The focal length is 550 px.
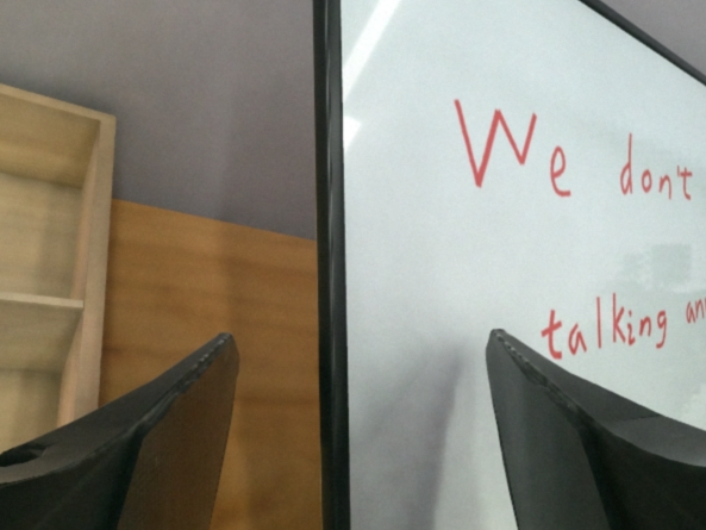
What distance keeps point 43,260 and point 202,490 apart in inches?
7.10

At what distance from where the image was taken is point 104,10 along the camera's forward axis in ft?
0.804

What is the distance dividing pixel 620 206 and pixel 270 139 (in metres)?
0.187

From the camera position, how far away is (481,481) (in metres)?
0.164

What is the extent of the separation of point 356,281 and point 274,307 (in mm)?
182

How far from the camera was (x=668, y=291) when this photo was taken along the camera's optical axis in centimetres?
26.4

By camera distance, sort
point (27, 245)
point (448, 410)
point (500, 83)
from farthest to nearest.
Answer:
point (27, 245), point (500, 83), point (448, 410)

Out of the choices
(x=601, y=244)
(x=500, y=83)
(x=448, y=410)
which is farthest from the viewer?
(x=601, y=244)

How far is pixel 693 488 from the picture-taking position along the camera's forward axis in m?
0.061

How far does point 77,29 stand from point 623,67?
0.789ft

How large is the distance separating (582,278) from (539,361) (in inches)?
4.17

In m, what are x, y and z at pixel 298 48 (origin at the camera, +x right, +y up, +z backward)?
(-0.027, 0.108, -0.278)

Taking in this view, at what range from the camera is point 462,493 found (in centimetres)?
15.9

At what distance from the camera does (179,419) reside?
0.105m

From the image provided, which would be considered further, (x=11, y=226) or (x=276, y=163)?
(x=276, y=163)

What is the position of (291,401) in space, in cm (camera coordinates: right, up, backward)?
(-3.1, -6.9, -27.7)

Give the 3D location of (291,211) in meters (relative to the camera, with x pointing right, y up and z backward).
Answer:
(-0.040, 0.035, -0.363)

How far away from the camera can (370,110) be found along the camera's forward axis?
14.2cm

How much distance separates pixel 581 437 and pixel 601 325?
14.6 centimetres

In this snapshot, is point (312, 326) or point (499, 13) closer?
point (499, 13)

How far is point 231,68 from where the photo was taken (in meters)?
0.278

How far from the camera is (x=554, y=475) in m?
0.099

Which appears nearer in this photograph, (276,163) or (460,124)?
(460,124)
